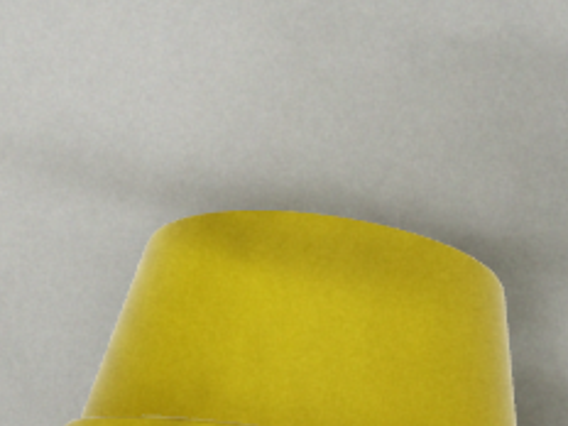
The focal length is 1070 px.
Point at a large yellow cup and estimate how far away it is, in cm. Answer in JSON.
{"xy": [214, 346], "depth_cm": 16.9}
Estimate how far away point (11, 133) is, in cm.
25.4
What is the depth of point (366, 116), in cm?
25.0
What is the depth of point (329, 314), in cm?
16.9
